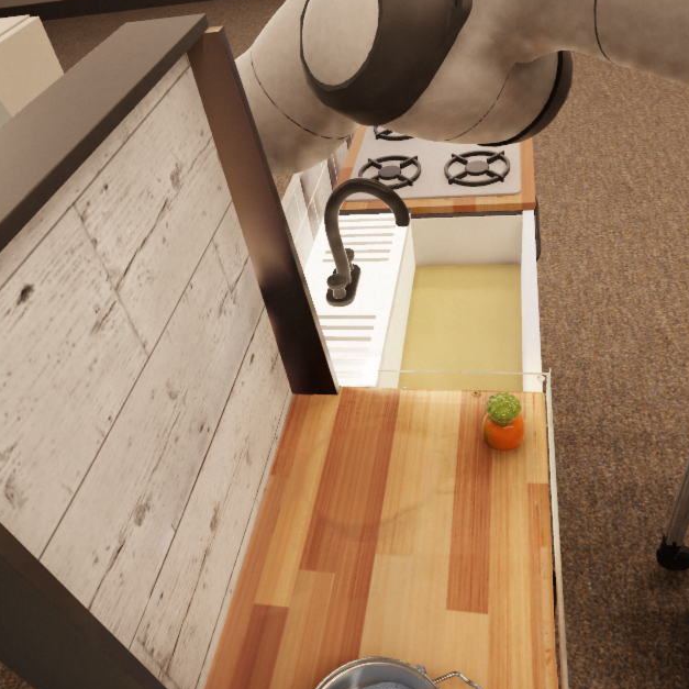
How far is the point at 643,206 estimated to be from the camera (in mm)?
1706

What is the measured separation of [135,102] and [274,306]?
263mm

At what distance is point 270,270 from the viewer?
1.848 ft

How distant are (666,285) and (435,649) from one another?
4.123 feet

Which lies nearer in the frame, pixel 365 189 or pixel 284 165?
pixel 284 165

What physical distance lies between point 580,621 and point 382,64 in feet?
2.925

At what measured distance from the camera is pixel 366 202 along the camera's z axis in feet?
3.012

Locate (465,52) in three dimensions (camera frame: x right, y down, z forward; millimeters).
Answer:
(72, -174, 389)

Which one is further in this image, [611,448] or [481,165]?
[611,448]

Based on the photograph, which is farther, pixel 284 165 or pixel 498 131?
pixel 284 165

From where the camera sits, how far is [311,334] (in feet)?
1.992

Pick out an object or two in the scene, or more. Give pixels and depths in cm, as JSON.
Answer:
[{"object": "steel pot", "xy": [369, 673], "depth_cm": 43.5}]

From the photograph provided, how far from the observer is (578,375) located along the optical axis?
4.335ft

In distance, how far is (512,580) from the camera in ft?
1.611

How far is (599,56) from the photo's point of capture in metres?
0.368

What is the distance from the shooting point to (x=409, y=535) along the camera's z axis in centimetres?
53.2

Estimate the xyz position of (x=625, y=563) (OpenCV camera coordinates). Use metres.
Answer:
(0.441, 0.342, 1.026)

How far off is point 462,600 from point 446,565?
0.030 m
